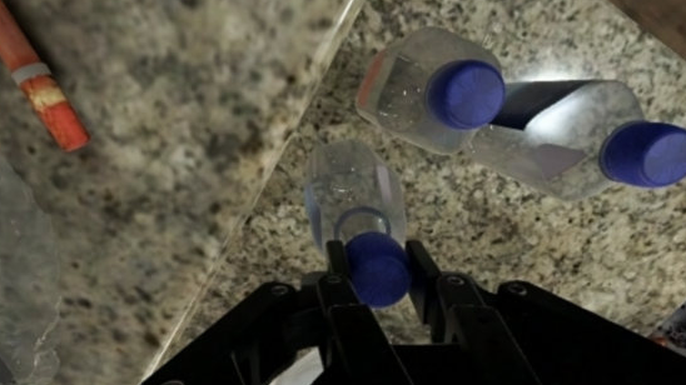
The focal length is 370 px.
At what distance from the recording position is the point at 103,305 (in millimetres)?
254

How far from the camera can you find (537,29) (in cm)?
34.4

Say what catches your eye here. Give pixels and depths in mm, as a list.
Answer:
- plastic bottle [541, 133]: 230 mm

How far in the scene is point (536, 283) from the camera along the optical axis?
41.1cm

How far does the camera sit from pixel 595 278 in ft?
1.362

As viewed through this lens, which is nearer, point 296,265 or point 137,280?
point 137,280

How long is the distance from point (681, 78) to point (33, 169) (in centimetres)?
52.3

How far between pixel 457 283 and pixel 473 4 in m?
0.286

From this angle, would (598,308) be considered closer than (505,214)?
No

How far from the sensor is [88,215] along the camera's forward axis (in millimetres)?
236

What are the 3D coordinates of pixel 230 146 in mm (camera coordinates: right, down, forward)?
(-73, -28, 233)

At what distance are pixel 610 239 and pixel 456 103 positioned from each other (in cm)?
33.3

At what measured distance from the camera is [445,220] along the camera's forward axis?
384 mm

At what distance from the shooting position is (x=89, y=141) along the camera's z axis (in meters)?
0.218

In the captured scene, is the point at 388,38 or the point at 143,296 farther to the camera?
the point at 388,38

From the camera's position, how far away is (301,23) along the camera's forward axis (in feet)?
0.718

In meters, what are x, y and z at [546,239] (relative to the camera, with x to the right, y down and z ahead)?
(0.205, 0.050, 0.398)

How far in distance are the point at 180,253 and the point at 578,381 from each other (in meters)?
0.230
